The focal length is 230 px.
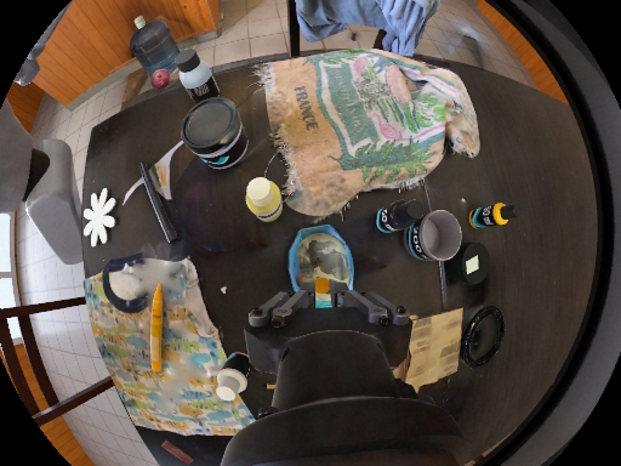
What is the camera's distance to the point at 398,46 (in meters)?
0.577

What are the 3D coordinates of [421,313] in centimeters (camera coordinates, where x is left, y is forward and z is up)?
(-16.1, 29.2, -11.7)

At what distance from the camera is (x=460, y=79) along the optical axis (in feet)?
1.102

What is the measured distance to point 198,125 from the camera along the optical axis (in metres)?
0.225

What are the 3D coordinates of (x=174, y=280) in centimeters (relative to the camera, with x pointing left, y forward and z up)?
(18.7, 27.3, -6.6)

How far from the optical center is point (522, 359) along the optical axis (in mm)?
294

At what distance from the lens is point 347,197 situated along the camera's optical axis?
0.299 m

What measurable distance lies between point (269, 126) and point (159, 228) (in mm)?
218

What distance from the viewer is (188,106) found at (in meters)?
0.303

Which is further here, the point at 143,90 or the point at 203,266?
the point at 143,90

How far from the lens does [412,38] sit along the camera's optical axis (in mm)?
536

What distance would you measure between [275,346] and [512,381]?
1.868 ft

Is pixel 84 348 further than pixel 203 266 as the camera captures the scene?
Yes

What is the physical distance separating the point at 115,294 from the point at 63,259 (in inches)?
22.64

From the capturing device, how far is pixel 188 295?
10.67 inches

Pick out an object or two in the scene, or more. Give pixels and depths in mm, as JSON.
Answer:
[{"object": "patterned cloth", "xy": [127, 299], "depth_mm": 265}, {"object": "open grey tub", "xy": [444, 239], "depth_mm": 286}, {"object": "water jug", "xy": [152, 47], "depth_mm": 860}, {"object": "printed tea towel", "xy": [320, 103], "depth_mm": 309}, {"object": "bottle", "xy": [204, 87], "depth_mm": 262}]

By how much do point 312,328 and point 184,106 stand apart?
38.4 centimetres
